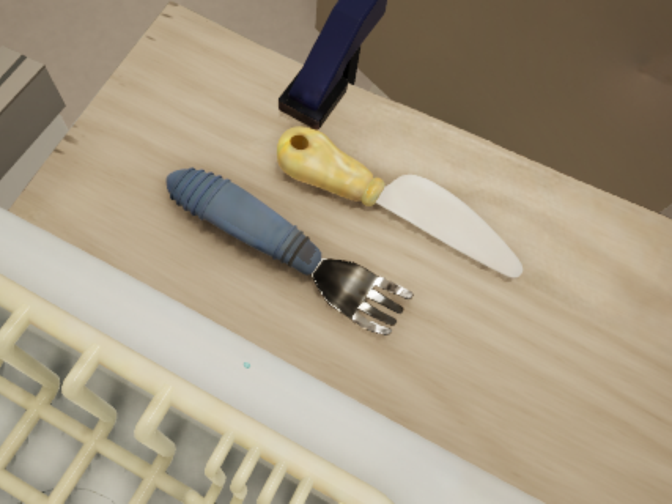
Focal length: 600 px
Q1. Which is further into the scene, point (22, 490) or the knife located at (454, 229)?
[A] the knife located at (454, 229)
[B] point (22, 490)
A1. A

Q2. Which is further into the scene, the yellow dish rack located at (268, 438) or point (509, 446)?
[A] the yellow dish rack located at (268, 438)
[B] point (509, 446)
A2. B

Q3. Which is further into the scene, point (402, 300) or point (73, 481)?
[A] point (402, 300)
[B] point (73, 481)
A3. A

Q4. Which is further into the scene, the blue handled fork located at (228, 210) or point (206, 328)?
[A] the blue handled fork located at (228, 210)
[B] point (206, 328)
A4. A

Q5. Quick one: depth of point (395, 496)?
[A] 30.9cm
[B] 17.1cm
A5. B

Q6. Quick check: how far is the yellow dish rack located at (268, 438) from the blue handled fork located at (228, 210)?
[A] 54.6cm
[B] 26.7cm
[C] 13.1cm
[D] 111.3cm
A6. C

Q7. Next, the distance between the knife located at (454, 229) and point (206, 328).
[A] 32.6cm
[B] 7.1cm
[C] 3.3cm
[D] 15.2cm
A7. D

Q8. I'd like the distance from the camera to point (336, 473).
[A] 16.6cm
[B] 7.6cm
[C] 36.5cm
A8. A

